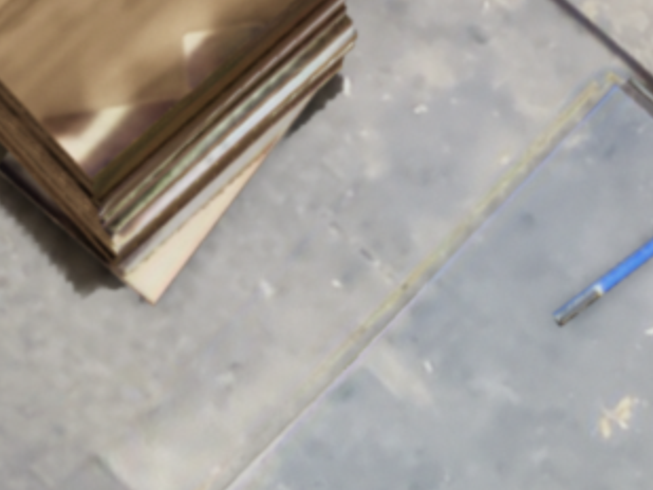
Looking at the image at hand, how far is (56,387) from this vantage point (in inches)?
50.53

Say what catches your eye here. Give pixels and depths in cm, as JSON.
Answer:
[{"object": "wooden plank", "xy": [104, 30], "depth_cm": 109.4}, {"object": "blue pencil", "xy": [580, 303], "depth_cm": 128.2}]

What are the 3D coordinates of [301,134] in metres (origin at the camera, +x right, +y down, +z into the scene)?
(-0.014, -0.060, 1.316)

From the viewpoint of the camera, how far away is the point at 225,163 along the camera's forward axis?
4.169 feet

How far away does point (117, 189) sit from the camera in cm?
114.2

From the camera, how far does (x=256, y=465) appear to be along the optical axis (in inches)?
49.84

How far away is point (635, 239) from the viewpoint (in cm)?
129.7

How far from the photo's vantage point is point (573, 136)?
1.308 metres

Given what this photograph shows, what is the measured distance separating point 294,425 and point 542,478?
133mm

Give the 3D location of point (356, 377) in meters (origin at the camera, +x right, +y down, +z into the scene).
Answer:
(0.016, 0.070, 1.277)

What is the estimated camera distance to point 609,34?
4.374 ft

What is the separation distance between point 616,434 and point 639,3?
0.791ft

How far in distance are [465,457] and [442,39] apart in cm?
23.3

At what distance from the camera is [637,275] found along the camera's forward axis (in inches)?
50.93
